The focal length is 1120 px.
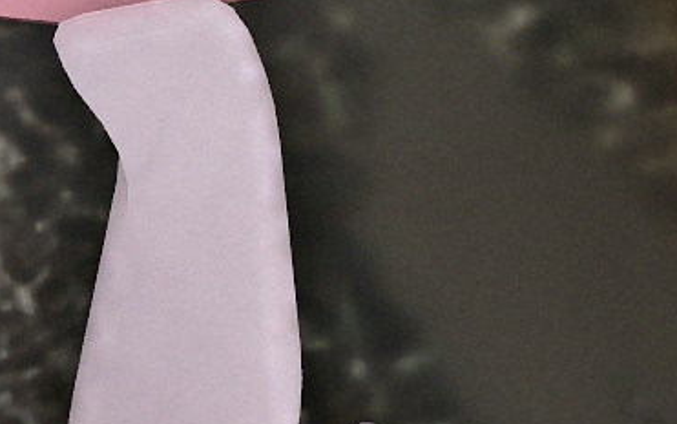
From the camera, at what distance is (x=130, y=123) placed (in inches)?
6.63

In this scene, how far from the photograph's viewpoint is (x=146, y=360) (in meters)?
0.165

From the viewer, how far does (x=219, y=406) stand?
0.541ft

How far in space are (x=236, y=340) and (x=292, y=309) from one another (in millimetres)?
11

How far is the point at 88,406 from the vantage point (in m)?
0.163

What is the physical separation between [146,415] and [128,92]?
0.160 ft

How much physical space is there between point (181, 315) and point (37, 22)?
0.057 metres

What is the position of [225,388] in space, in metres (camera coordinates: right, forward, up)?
(-0.017, 0.165, -0.026)

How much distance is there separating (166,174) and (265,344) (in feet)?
0.097

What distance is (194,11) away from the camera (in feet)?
0.566

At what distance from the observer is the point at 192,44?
0.560 ft

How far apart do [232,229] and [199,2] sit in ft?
0.119

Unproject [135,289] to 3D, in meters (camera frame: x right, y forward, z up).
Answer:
(-0.030, 0.166, -0.012)

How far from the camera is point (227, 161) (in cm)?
16.9

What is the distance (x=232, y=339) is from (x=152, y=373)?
1.3cm

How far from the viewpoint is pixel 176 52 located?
0.170 m

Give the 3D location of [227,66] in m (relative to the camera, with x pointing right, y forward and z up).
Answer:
(-0.017, 0.171, 0.022)

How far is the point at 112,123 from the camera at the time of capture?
16.8 cm
